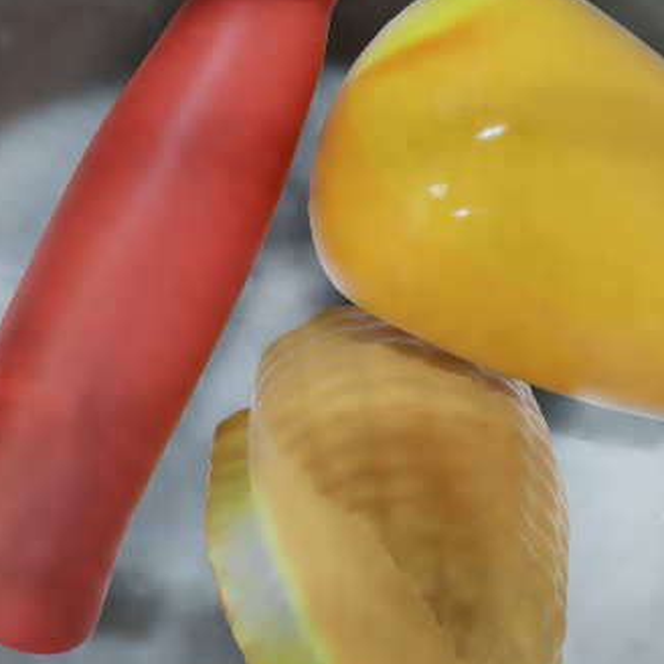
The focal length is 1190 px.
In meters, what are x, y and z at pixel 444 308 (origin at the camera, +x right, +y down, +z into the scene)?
(0.009, -0.002, 0.101)

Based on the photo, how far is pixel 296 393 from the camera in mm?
116

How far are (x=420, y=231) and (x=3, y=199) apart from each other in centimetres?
5.3

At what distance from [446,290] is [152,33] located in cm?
4.4

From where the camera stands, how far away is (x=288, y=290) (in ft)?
0.431

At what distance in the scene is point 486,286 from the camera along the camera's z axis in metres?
0.098

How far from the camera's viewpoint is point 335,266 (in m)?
0.105

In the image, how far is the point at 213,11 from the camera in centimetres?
10.5

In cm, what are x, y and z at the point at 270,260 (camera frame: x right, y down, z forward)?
(-0.7, -0.8, 13.0)

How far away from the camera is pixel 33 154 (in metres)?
0.125

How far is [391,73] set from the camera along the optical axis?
99 mm

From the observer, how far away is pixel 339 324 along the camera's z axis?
12.6 cm

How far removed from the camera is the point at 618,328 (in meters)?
0.101

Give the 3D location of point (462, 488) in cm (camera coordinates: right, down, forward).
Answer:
(1.1, 1.3, 10.1)

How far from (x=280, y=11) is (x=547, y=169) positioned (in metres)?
0.029

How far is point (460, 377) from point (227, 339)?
3.0cm

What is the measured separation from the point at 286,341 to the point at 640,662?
55 mm
